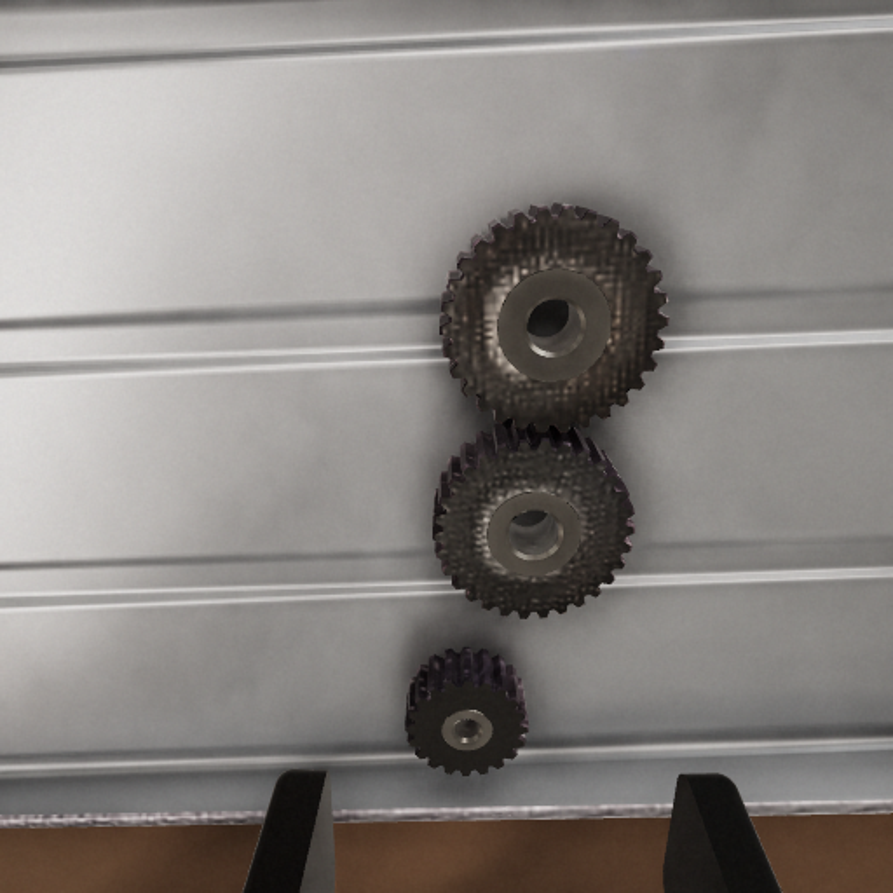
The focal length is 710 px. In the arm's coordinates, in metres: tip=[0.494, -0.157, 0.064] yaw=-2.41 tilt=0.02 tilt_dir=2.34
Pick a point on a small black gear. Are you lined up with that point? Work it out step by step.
Small black gear: pixel (456, 715)
Going straight down, the gripper lands at: (485, 634)
Gap right in the picture ≈ -0.005 m
Gap up in the picture ≈ -0.010 m
Picture right, in the arm's axes = (cos(yaw), sin(yaw)) = (cos(-2.41), sin(-2.41)) = (-0.744, -0.668)
Picture up, in the arm's axes = (-sin(yaw), cos(yaw)) = (0.668, -0.744)
Move = gap right × picture right + gap up × picture up = -0.005 × (-0.744, -0.668) + (-0.010) × (0.668, -0.744) = (-0.003, 0.011) m
New position = tip + move = (0.494, -0.157) + (-0.003, 0.011) = (0.491, -0.146) m
Length of the move = √((-0.003)² + 0.011²) = 0.011 m
Lined up (within 0.02 m)? 0.011 < 0.02, so yes
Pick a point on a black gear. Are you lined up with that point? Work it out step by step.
Black gear: pixel (558, 565)
Going straight down, the gripper lands at: (485, 634)
Gap right in the picture ≈ 0.011 m
Gap up in the picture ≈ 0.021 m
Picture right, in the arm's axes = (cos(yaw), sin(yaw)) = (cos(-2.41), sin(-2.41)) = (-0.744, -0.668)
Picture up, in the arm's axes = (-sin(yaw), cos(yaw)) = (0.668, -0.744)
Move = gap right × picture right + gap up × picture up = 0.011 × (-0.744, -0.668) + 0.021 × (0.668, -0.744) = (0.006, -0.023) m
New position = tip + move = (0.494, -0.157) + (0.006, -0.023) = (0.500, -0.180) m
Length of the move = √(0.006² + (-0.023)²) = 0.024 m
Lined up (within 0.02 m)? 0.024 ≥ 0.02, so no
